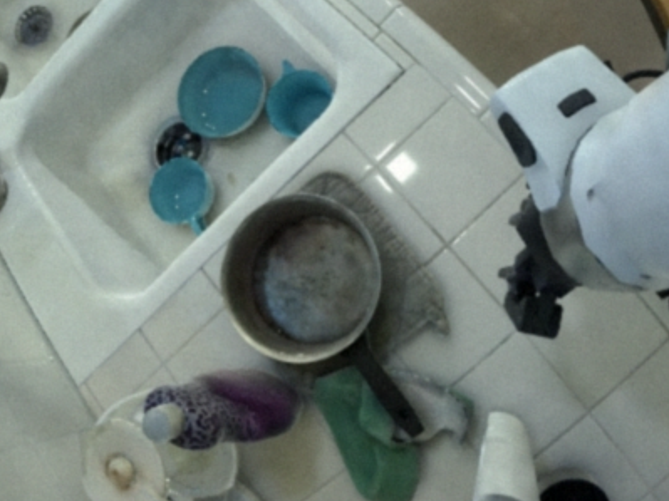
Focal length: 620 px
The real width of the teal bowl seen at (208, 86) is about 13.7 cm.
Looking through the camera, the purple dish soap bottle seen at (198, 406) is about 47.1 cm away.
